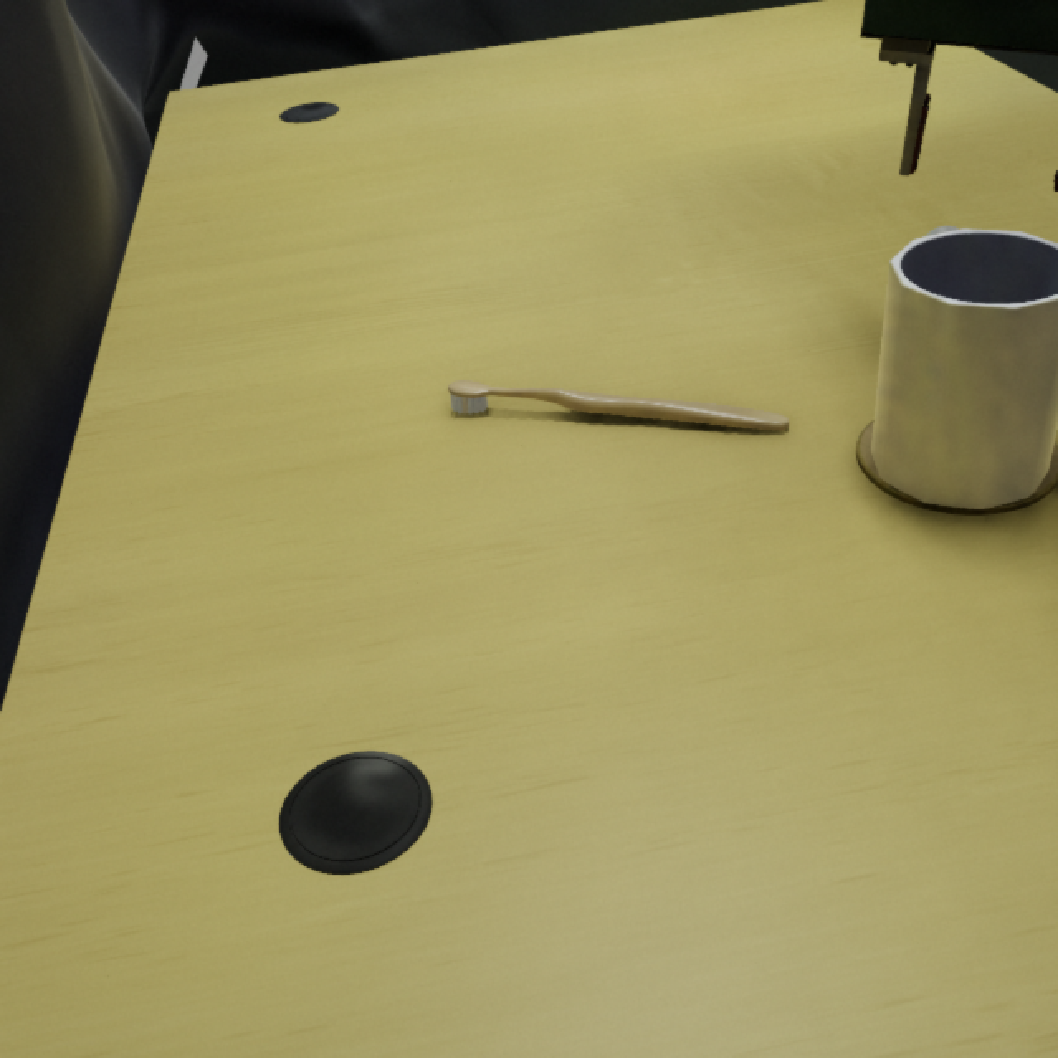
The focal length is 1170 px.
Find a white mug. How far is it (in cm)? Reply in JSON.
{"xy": [991, 323], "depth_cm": 50.0}
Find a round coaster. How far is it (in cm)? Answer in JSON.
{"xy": [862, 460], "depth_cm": 59.8}
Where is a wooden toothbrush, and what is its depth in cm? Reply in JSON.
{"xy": [467, 395], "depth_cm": 66.8}
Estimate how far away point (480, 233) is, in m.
0.887
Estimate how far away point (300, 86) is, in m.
1.247
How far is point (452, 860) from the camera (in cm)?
42.7
